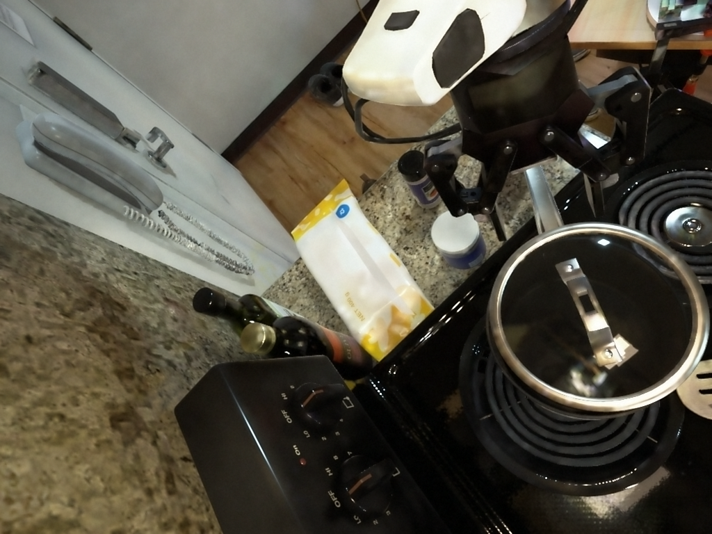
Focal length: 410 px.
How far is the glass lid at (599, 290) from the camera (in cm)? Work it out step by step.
Physical size ≈ 17.6 cm
Edges: (599, 222), (599, 411)
Apparent size = 411 − 222 = 189 px
Distance from the camera = focal length × physical size ÷ apparent size = 410 × 17.6 ÷ 189 = 38.2 cm
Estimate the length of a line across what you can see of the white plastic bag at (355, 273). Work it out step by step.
Physical size ≈ 12.9 cm
Edges: (326, 294), (391, 248)
Apparent size = √((391 − 326)² + (294 − 248)²) = 80 px
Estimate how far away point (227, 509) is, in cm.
29.8
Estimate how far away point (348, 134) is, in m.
2.003
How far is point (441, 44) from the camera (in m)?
0.181
